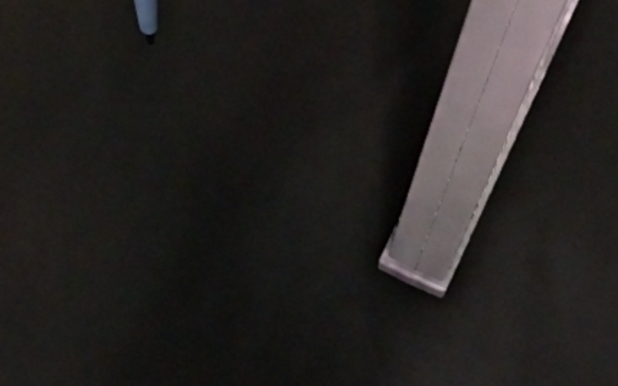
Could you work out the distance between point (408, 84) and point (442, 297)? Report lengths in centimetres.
8.2

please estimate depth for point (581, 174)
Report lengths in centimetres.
41.8

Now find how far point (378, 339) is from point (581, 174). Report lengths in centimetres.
9.7

